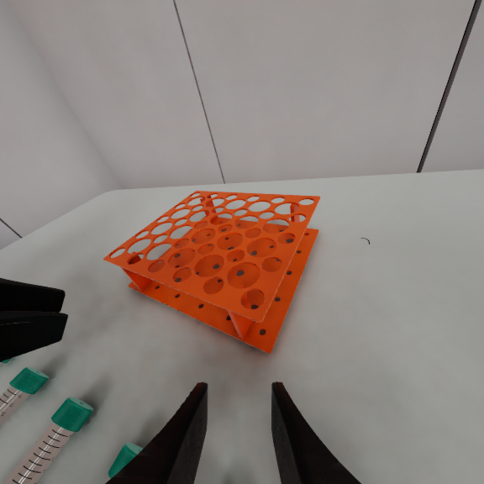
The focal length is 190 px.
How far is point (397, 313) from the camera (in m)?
0.170
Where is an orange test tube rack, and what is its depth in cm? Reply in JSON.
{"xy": [232, 289], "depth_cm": 15.2}
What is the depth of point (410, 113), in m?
0.313
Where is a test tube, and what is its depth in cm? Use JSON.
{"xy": [57, 437], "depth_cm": 13.6}
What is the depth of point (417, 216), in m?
0.259
